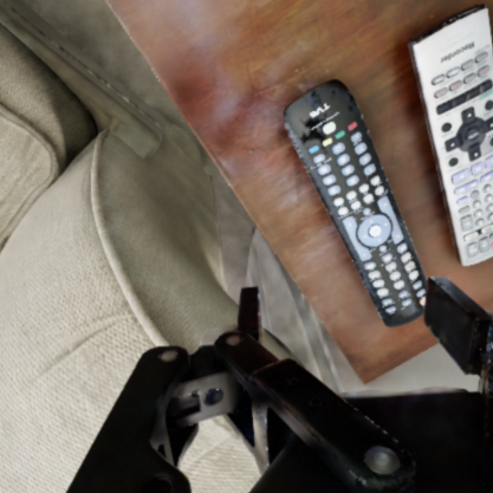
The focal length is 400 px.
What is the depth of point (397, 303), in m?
0.335
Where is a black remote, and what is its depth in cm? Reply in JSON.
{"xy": [369, 195], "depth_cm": 28.7}
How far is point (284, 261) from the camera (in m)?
0.334
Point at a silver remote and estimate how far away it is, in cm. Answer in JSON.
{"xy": [456, 84], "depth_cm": 26.7}
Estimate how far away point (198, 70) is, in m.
0.262
